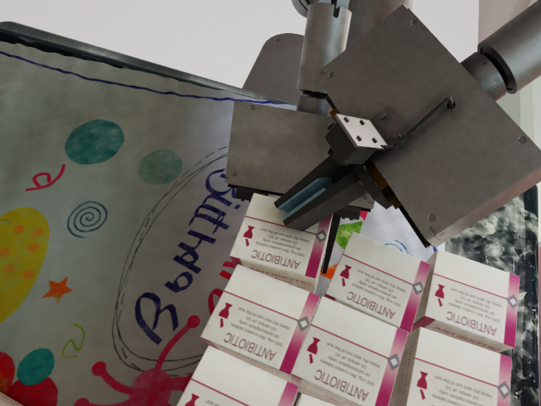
[request] Which is nearer in depth, the spot at (352, 343) or the spot at (433, 113)?
[reply] The spot at (433, 113) is in front.
[request] Which is nearer in depth, the spot at (400, 96) or the spot at (395, 387)?
[reply] The spot at (400, 96) is in front.
[request] Which is nearer in depth, the spot at (504, 115) or the spot at (348, 99)?
[reply] The spot at (504, 115) is in front.
[request] How much is the distance from the box at (360, 355) to the spot at (400, 96)?
[reply] My estimate is 18.2 cm.
[request] Tell me how far into the scene the box at (360, 355) sits, measured from the camera.
[reply] Looks like 26.5 cm.
